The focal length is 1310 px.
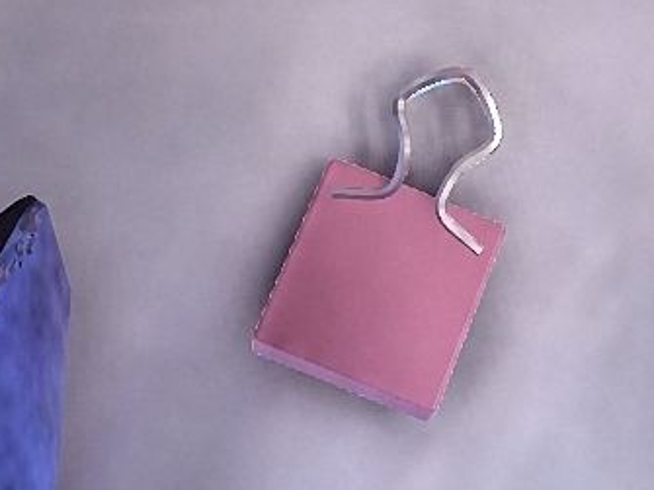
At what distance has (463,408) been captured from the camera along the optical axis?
119mm

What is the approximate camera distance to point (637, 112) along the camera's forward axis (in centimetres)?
11.6

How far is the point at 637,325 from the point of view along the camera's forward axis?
117mm

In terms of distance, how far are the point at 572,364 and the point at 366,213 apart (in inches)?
0.91

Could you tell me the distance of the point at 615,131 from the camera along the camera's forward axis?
11.6 cm

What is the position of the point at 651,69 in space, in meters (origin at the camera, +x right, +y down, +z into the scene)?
(0.029, -0.016, 0.116)

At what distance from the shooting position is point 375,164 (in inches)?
4.67

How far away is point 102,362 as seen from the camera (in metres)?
0.122

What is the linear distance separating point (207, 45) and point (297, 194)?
0.016m

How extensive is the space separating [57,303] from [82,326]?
35 millimetres

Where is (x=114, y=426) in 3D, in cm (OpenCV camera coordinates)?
(-1.9, 1.6, 12.2)

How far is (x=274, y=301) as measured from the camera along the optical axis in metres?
0.113

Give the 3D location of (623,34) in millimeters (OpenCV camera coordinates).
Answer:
(27, -19, 116)

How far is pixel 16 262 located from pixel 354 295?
3.9 cm

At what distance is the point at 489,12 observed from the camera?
11.7 cm

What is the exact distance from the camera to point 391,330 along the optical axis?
0.113 metres

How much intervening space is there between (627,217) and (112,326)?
48 millimetres
